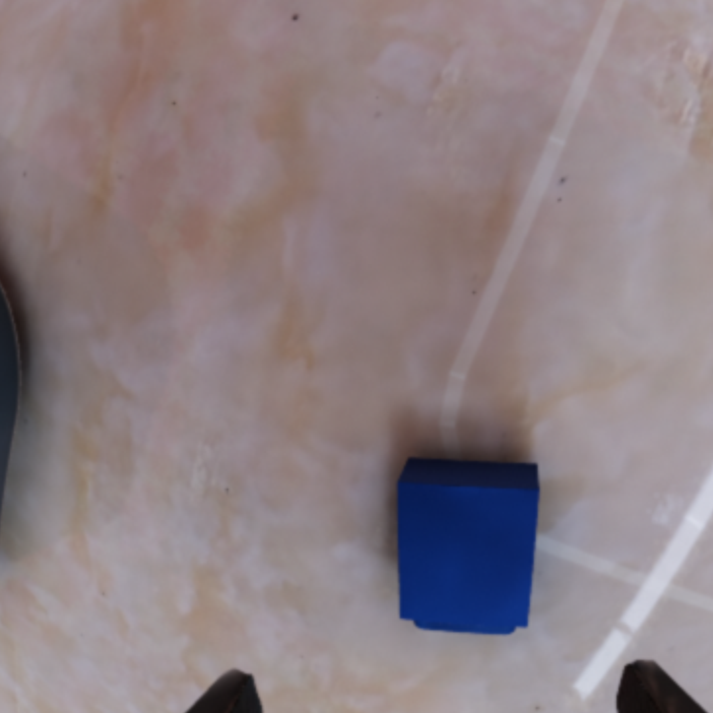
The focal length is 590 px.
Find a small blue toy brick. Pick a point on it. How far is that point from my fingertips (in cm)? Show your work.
Where the fingertips would meet: pixel (437, 703), depth: about 8.8 cm
Small blue toy brick: pixel (475, 509), depth: about 12.9 cm
Ahead = object depth - fingertip depth = 12.9 - 8.8 = 4.1 cm
Right of the fingertips: about 0.8 cm
Down from the fingertips: about -2.4 cm
Straight-line distance = sqrt(ahead^2 + right^2 + down^2) = sqrt(4.1^2 + 0.8^2 + (-2.4)^2) = 4.8 cm
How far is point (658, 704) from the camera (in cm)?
7.3
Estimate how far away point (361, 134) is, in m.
0.134
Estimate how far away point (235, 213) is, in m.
0.140
